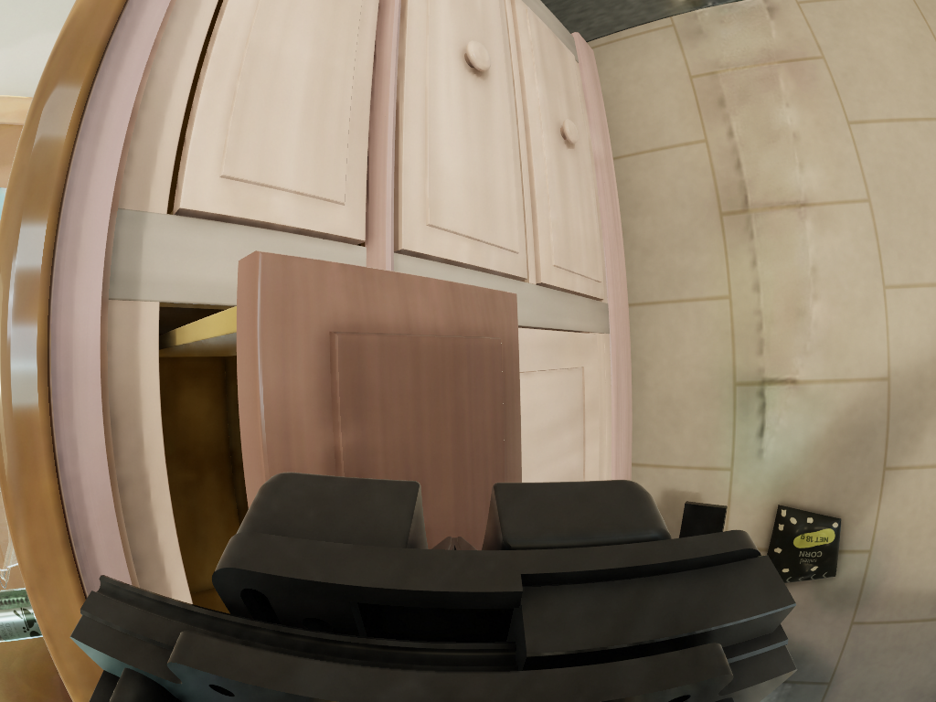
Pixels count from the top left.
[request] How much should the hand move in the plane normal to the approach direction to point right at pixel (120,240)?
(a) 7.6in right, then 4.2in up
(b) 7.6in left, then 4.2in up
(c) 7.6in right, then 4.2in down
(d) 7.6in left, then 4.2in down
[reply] (b)
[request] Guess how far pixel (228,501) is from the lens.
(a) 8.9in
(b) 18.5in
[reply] (b)
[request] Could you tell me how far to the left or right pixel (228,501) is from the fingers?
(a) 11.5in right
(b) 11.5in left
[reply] (b)
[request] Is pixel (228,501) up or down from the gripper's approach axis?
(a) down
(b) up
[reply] (a)
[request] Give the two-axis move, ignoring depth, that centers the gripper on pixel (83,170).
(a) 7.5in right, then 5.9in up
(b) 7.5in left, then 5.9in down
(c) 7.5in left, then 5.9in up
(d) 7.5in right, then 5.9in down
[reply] (c)
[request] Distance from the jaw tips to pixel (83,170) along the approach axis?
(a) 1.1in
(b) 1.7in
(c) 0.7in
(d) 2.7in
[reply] (d)
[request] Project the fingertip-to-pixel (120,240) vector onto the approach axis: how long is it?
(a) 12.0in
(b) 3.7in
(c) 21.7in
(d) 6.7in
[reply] (b)
